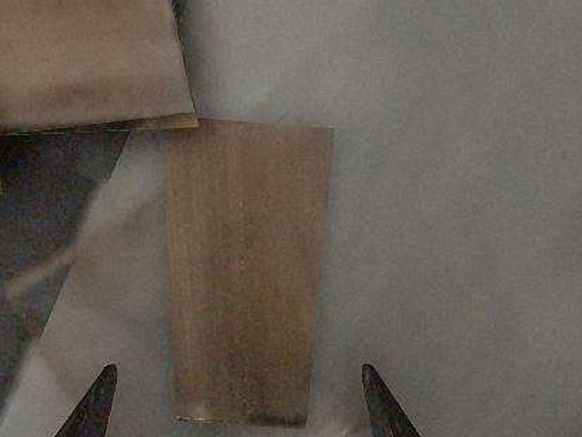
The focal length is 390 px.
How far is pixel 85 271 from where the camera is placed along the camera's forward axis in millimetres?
135

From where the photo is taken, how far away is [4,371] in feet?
0.446

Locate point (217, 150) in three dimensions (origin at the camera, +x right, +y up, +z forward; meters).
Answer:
(-0.026, 0.023, 0.133)

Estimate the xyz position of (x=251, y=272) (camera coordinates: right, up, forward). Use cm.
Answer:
(-1.5, -2.0, 13.9)

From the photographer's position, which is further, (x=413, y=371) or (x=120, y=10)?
(x=413, y=371)

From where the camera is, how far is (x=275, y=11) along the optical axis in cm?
13.4

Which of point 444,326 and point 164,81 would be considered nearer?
point 164,81

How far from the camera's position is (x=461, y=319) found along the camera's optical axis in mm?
153

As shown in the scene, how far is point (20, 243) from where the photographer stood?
0.132m

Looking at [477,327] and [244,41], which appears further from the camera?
[477,327]

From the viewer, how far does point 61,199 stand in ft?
0.434

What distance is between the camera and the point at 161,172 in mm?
135

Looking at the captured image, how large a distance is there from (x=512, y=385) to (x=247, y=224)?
0.123m

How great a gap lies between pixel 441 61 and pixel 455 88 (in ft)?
0.033

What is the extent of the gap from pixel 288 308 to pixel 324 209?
0.127ft

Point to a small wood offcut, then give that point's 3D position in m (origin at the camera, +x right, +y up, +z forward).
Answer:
(250, 274), at (-0.016, -0.021, 0.139)

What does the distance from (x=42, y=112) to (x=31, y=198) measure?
3.7 centimetres

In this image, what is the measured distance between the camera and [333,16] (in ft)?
0.446
